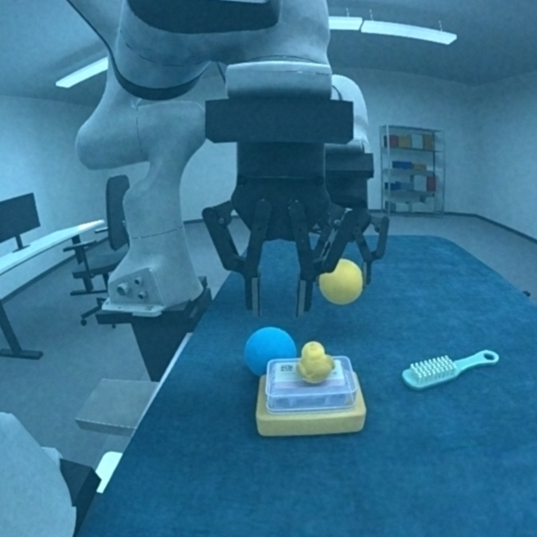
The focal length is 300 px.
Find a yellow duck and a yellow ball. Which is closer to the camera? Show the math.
Yellow duck: pixel (317, 361), depth ≈ 27.0 cm
Yellow ball: pixel (335, 290), depth ≈ 38.8 cm
Comparison: 27.0 < 38.8
Answer: yellow duck
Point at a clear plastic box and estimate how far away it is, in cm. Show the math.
Pixel: (293, 399)
Opposite edges: (265, 387), (356, 383)
Size in the image = √((356 − 265)² + (387 − 383)²) = 91 px
True size ≈ 8.8 cm
Depth = focal length × true size / size in the image = 300 × 8.8 / 91 = 29.0 cm
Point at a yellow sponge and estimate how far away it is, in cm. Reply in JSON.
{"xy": [275, 425], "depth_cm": 27.7}
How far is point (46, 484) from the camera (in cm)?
17.4
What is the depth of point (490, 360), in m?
0.335
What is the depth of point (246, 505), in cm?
21.8
